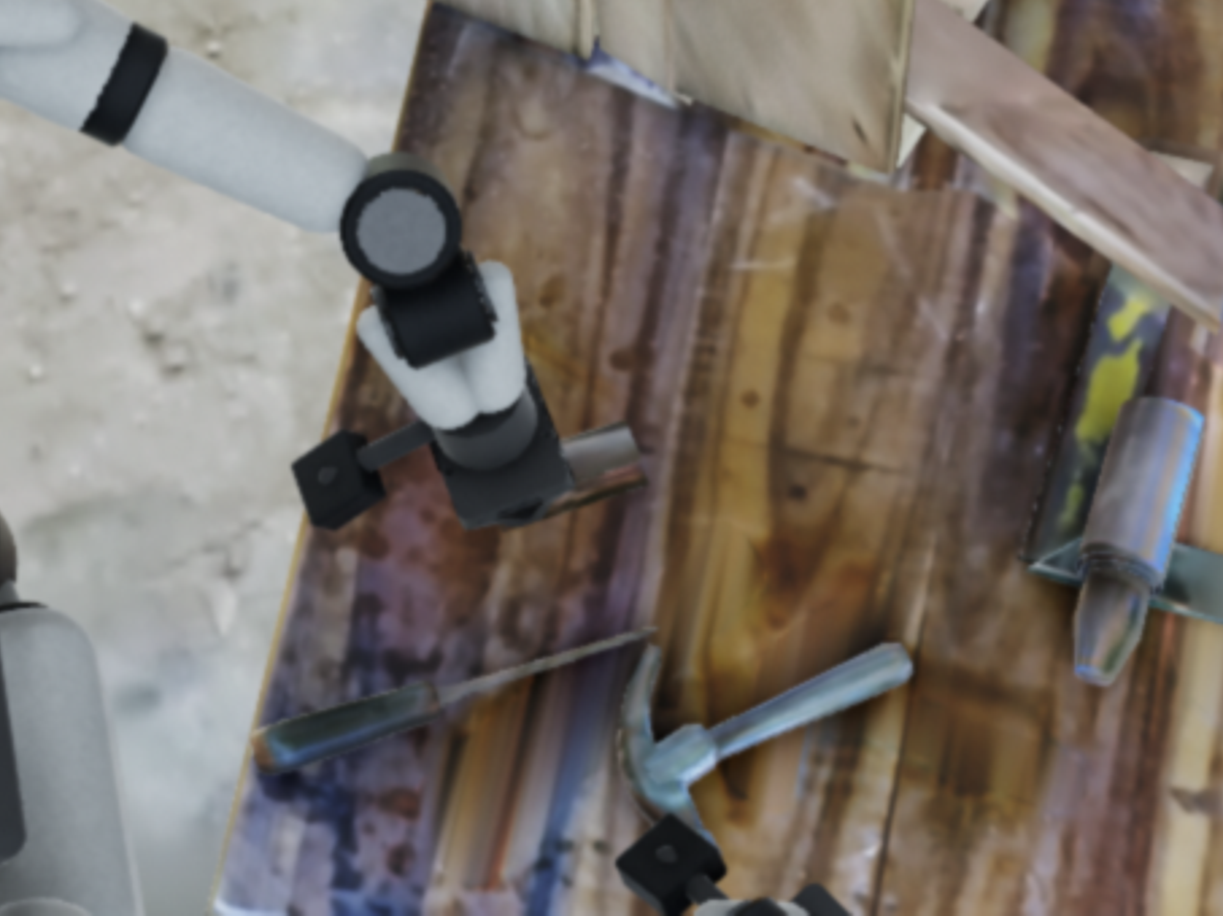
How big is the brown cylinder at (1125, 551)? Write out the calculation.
True size ≈ 17.3 cm
Endpoints: (1090, 683), (1166, 400)
Apparent size = sqrt((1166 - 1090)^2 + (683 - 400)^2) = 293 px
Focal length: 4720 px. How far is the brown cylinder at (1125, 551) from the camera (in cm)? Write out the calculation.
Distance from the camera = focal length * true size / apparent size = 4720 * 17.3 / 293 = 278.7 cm
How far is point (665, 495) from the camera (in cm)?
278.6
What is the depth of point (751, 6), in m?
2.75
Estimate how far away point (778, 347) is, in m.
2.83
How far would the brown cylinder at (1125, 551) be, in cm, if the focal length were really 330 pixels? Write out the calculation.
Distance from the camera = focal length * true size / apparent size = 330 * 17.3 / 293 = 19.5 cm
